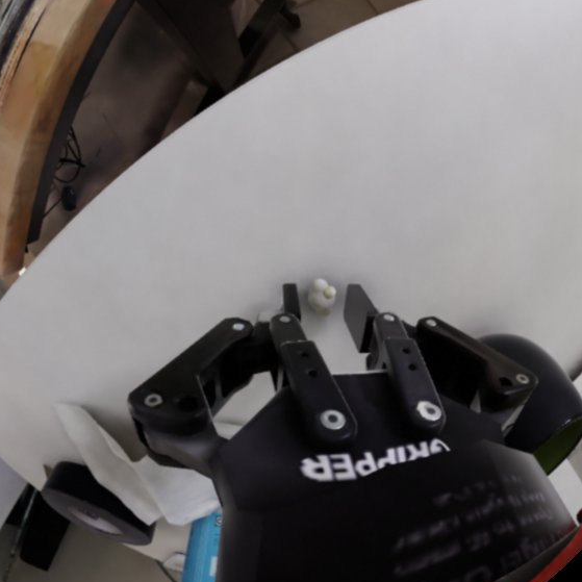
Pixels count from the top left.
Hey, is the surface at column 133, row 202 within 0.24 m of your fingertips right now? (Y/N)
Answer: Y
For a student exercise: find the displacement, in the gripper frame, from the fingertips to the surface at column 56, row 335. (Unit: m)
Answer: left 0.195 m, down 0.046 m, forward 0.012 m
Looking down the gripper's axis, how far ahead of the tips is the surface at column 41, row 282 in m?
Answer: about 0.012 m
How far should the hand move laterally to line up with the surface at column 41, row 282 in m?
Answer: left 0.195 m
